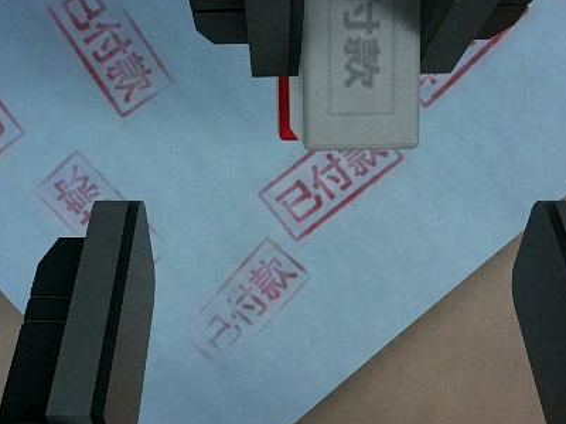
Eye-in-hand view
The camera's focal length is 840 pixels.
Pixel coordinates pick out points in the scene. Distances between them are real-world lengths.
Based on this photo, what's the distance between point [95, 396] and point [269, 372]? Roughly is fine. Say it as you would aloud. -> fourteen centimetres
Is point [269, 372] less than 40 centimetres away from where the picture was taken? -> yes
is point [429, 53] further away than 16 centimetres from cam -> no
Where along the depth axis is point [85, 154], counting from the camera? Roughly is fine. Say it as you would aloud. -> twenty-two centimetres
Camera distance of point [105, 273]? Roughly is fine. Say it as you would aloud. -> eleven centimetres
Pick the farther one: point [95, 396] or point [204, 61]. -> point [204, 61]
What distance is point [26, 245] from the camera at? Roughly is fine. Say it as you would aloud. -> twenty-two centimetres
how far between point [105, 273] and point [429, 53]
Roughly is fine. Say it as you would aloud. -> five centimetres
